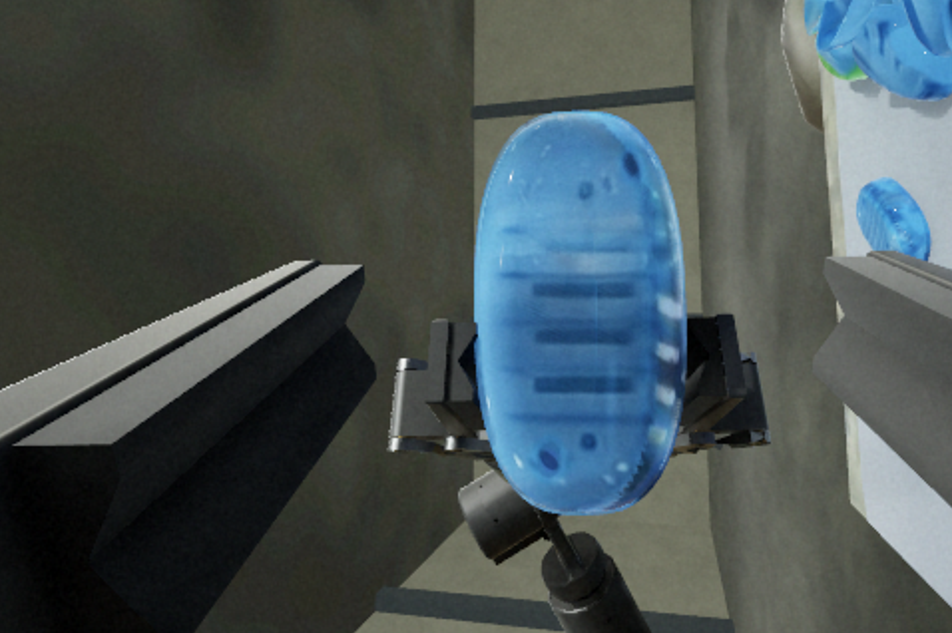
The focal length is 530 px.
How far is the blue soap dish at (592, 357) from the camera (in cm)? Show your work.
Real size ≈ 10.3 cm
Edges: (580, 111), (580, 515)
Size in pixels = 515 − 111 = 404 px
Distance from the camera = focal length × real size / size in pixels = 530 × 10.3 / 404 = 13.5 cm
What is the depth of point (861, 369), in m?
0.08
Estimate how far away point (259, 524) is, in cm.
5.9
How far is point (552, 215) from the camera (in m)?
0.14
